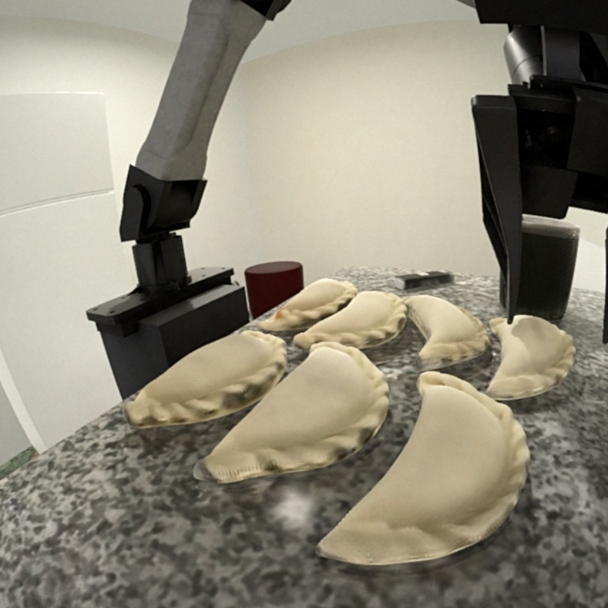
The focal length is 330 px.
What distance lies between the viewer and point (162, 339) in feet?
0.964

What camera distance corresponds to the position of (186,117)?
26.2 cm

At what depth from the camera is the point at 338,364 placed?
14.6cm

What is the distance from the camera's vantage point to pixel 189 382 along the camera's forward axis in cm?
14.5

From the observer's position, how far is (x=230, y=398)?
0.461 ft

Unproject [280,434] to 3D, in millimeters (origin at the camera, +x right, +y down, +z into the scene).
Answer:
(-8, 48, 114)

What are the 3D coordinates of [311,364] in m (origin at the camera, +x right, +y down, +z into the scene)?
(0.004, 0.027, 0.145)

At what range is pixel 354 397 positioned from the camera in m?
0.130

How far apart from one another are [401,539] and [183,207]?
0.350 meters

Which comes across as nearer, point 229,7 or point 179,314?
point 229,7

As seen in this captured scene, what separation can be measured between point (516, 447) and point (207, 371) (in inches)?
5.41

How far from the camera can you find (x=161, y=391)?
143mm

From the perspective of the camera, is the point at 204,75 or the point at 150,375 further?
the point at 150,375

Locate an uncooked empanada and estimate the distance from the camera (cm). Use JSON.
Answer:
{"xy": [525, 363], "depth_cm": 14.2}

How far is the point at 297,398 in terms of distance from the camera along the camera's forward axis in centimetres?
12.3

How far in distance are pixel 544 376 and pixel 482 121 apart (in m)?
0.126

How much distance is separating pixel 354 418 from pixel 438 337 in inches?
3.30
